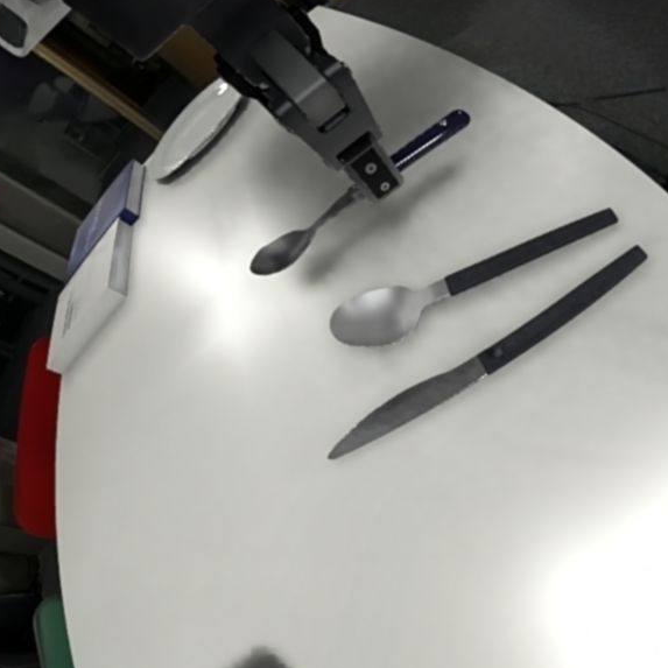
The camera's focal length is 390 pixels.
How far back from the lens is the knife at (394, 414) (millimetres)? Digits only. 218
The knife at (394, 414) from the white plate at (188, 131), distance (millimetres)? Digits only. 667
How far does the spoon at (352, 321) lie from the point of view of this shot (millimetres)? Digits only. 249
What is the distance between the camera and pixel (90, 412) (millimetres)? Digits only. 455
